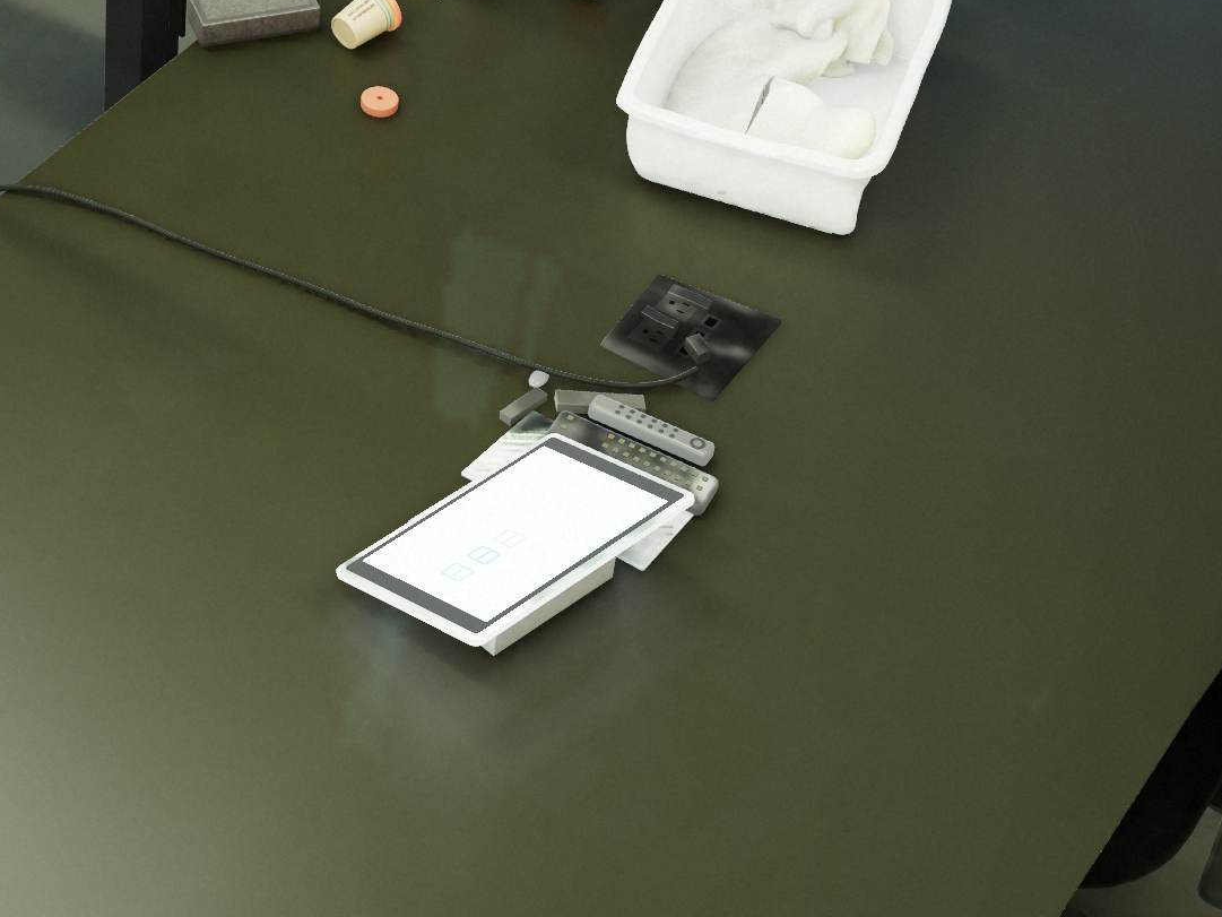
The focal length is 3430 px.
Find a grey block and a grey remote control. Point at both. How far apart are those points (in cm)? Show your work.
Grey block: at (239, 11), depth ~ 343.5 cm
Grey remote control: at (607, 408), depth ~ 310.2 cm
Difference across the image ~ 54.3 cm
Depth difference = 343.5 - 310.2 = 33.3 cm
Total distance = sqrt(difference across the image**2 + depth difference**2) = sqrt(54.3**2 + 33.3**2) = 63.7 cm
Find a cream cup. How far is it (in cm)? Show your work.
Location: (369, 15)
Edges: (336, 37), (387, 2)
Size in the image = sqrt((387 - 336)**2 + (37 - 2)**2) = 62 px
Physical size ~ 6.3 cm
Distance from the camera = focal length * physical size / size in the image = 3430 * 6.3 / 62 = 348.5 cm
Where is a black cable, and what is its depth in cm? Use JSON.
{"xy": [343, 299], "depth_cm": 317.9}
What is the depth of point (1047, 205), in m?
3.416
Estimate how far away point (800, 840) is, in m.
2.788
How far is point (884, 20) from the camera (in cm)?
349.4
